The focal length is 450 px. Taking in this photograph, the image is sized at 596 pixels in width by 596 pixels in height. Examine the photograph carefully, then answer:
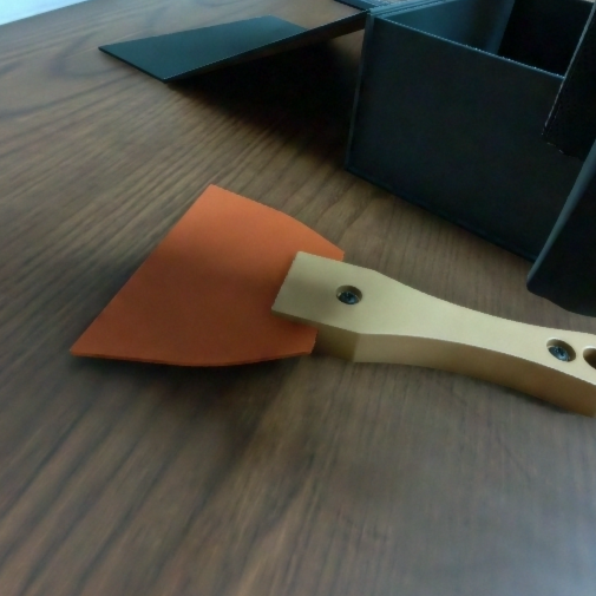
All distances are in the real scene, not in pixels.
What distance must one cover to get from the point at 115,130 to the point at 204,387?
0.190m

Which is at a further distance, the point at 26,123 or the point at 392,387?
the point at 26,123

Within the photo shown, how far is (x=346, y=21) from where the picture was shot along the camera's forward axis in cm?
21.2

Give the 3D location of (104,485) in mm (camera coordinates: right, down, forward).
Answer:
(-53, 51, 129)

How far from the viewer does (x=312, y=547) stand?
0.400 feet

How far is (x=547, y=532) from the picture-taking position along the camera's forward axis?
129 mm

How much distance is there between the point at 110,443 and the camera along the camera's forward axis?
0.137 m

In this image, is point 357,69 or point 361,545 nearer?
point 361,545

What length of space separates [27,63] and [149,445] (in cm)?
32.2

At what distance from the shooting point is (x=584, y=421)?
155 mm

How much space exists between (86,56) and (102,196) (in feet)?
0.648

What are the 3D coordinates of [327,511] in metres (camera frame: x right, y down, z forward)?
(0.008, 0.059, 0.128)

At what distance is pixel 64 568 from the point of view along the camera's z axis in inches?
4.52

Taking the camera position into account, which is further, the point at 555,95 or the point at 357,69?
the point at 357,69

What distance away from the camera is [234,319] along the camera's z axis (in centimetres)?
15.6

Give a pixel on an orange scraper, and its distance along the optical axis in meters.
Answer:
[217,253], 0.179 meters

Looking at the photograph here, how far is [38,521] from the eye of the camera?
0.398 ft
